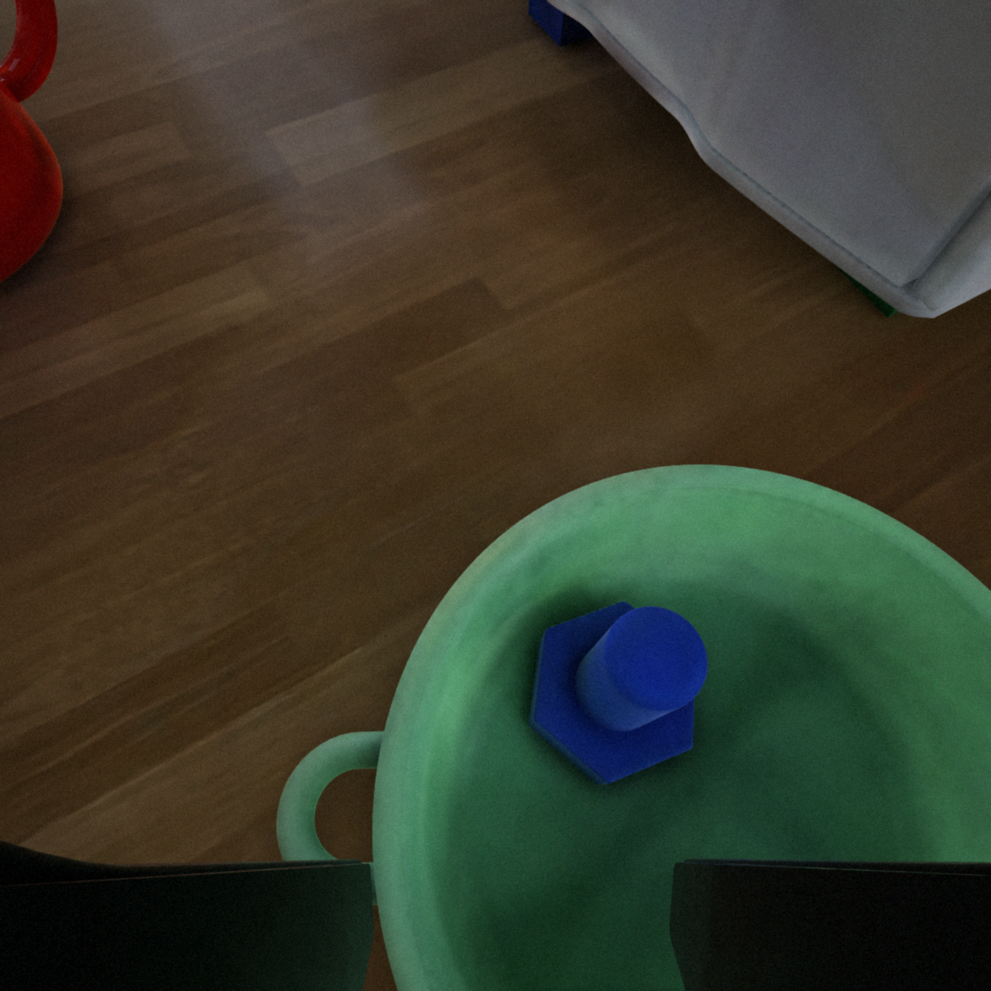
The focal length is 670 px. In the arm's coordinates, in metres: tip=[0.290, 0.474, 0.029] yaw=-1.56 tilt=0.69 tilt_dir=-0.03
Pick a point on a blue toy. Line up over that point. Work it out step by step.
Blue toy: at (601, 721)
Going straight down, the gripper lands at: (496, 857)
Error right in the image ≈ 0.027 m
Error up in the image ≈ 0.032 m
Image right, in the arm's axes = (cos(yaw), sin(yaw)) = (cos(-1.56), sin(-1.56)) = (0.011, -1.000)
Image up, in the arm's axes = (-sin(yaw), cos(yaw)) = (1.000, 0.011)
Move = error right × image right + error up × image up = 0.027 × (0.011, -1.000) + 0.032 × (1.000, 0.011) = (0.032, -0.027) m
Target = tip + move = (0.290, 0.474) + (0.032, -0.027) = (0.322, 0.447) m
Distance to move = √(0.032² + (-0.027)²) = 0.042 m
Lined up to begin with (within 0.02 m)? 0.042 ≥ 0.02, so no
